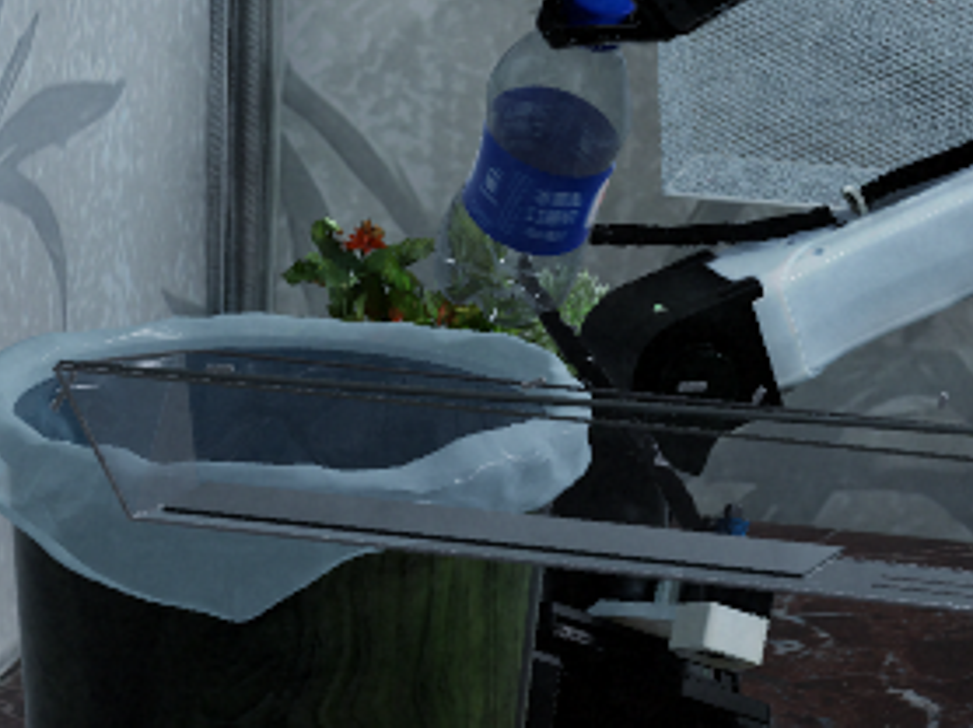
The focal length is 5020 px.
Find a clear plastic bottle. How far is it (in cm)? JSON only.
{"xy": [491, 260], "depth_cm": 203.7}
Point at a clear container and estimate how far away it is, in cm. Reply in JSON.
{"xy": [411, 449], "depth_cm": 157.8}
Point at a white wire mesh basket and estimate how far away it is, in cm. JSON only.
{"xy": [754, 169], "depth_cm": 278.9}
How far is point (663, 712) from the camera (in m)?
2.159
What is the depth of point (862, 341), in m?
2.246
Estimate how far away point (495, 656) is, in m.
1.976
